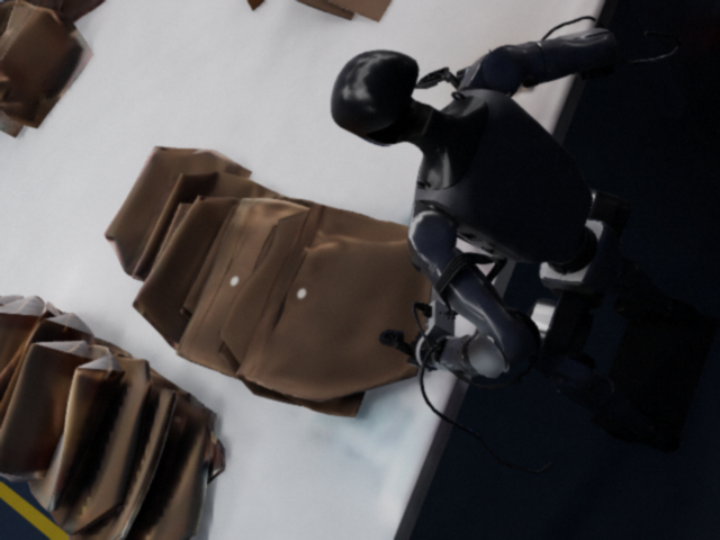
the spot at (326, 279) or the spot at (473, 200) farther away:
The spot at (326, 279).
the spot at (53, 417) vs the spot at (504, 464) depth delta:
0.4 m.
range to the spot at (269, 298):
1.5 m.
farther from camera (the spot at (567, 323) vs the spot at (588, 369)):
The spot at (588, 369).
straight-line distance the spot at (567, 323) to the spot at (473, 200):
0.4 m.
